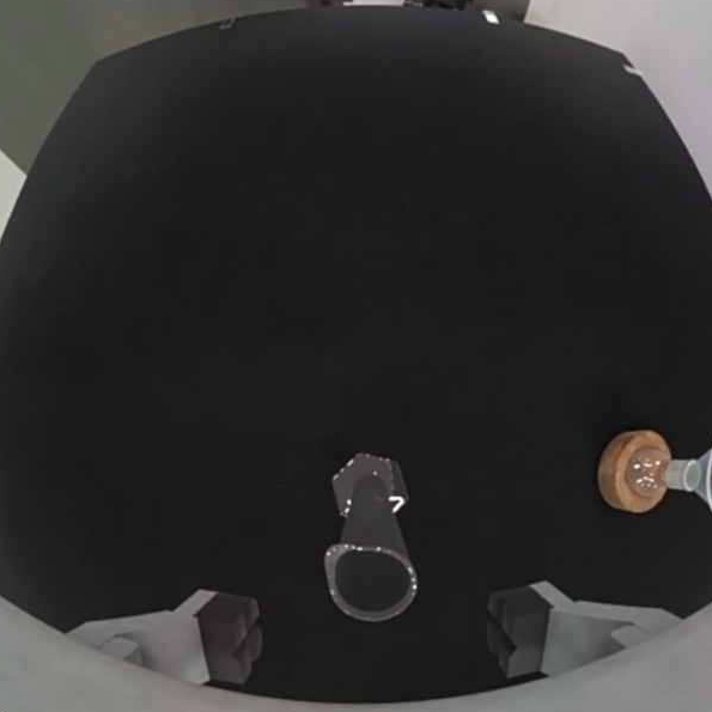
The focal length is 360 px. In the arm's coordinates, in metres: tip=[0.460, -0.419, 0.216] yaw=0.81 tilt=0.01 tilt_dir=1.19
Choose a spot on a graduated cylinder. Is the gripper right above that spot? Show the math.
Graduated cylinder: at (378, 586)
Where the gripper would land: (370, 505)
Error right in the image ≈ 0.003 m
Error up in the image ≈ -0.011 m
Image right, in the arm's axes = (cos(yaw), sin(yaw)) = (cos(0.81), sin(0.81)) = (0.689, 0.724)
Image up, in the arm's axes = (-sin(yaw), cos(yaw)) = (-0.724, 0.689)
Move = error right × image right + error up × image up = 0.003 × (0.689, 0.724) + (-0.011) × (-0.724, 0.689) = (0.010, -0.005) m
New position = tip + move = (0.460, -0.419) + (0.010, -0.005) = (0.470, -0.424) m
Length of the move = √(0.010² + (-0.005)²) = 0.011 m
Lined up (within 0.02 m)? 0.011 < 0.02, so yes
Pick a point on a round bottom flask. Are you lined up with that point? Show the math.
Round bottom flask: at (656, 470)
Where the gripper would land: (370, 505)
Error right in the image ≈ 0.247 m
Error up in the image ≈ -0.006 m, after correcting for the viewing angle (in raw pixels, the point is above the landing spot)
Image right, in the arm's axes = (cos(yaw), sin(yaw)) = (cos(0.81), sin(0.81)) = (0.689, 0.724)
Image up, in the arm's axes = (-sin(yaw), cos(yaw)) = (-0.724, 0.689)
Move = error right × image right + error up × image up = 0.247 × (0.689, 0.724) + (-0.006) × (-0.724, 0.689) = (0.175, 0.175) m
New position = tip + move = (0.460, -0.419) + (0.175, 0.175) = (0.635, -0.244) m
Length of the move = √(0.175² + 0.175²) = 0.247 m
Lined up (within 0.02 m)? 0.247 ≥ 0.02, so no
